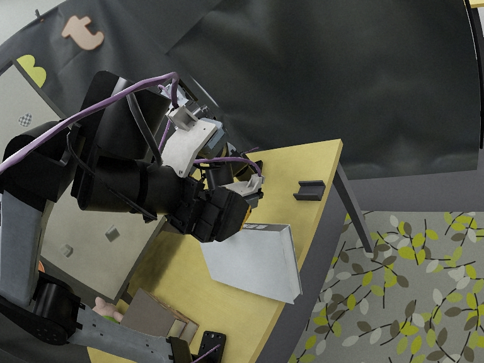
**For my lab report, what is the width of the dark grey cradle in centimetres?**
5.7 cm.

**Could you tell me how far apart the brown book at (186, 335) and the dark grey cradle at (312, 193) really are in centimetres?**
52.0 cm.

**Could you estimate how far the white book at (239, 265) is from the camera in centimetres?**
50.2 cm.

